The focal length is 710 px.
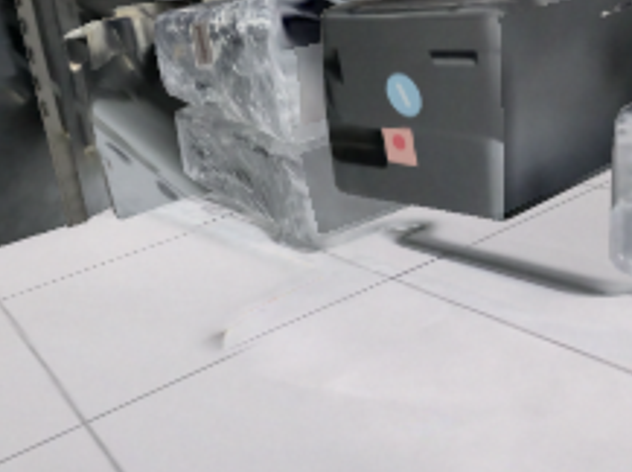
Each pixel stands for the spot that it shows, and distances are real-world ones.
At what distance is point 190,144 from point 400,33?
570 millimetres

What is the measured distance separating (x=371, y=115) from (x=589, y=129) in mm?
228

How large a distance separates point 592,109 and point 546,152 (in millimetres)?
83

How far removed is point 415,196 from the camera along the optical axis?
2.699 ft

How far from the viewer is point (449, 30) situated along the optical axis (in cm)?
68.8

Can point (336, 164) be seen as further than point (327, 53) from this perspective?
Yes

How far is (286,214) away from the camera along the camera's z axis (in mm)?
1017

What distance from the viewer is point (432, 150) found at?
0.774 meters

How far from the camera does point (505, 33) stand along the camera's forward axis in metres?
0.653

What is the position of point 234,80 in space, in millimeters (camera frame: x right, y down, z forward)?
(-113, -221, 971)

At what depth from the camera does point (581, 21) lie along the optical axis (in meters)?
0.724

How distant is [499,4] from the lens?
650 mm

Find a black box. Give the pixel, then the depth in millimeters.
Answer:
[429, 24], 706 millimeters

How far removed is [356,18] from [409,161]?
0.172 metres

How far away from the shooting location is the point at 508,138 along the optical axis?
70.0 centimetres

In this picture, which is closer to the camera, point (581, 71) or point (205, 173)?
point (581, 71)

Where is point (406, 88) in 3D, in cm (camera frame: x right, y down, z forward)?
(9.8, -16.2, 77.1)

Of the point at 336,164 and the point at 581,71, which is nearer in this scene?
the point at 581,71
